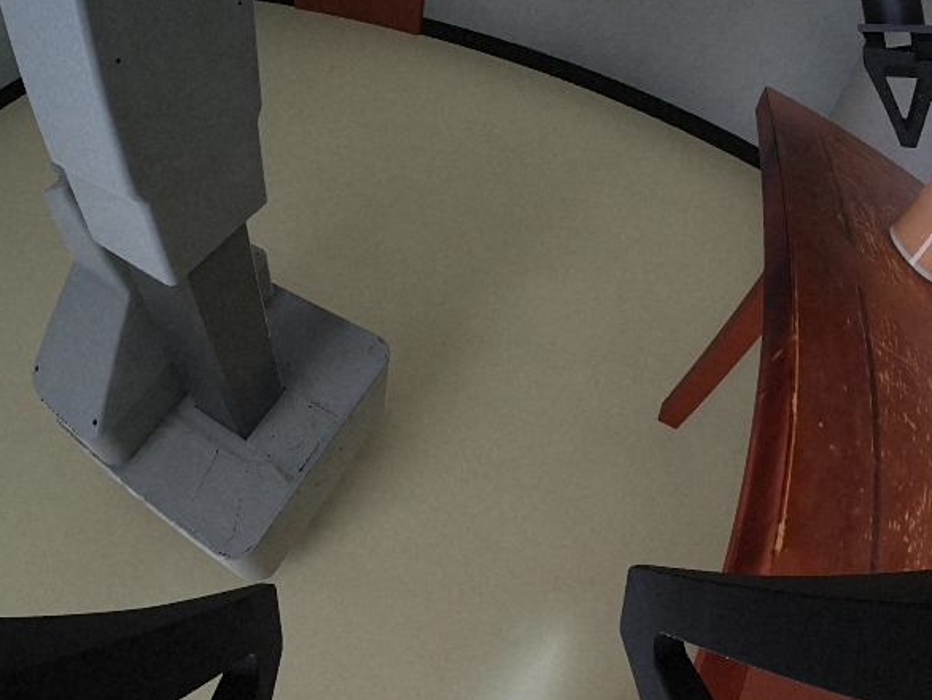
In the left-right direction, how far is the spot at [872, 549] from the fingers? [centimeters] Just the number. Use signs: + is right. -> +28.5
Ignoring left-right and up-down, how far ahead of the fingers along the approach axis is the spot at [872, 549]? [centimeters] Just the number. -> 14.5
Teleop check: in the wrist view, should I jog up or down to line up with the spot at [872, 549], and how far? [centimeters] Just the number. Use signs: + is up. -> -9.7
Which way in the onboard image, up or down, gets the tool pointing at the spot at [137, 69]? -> up
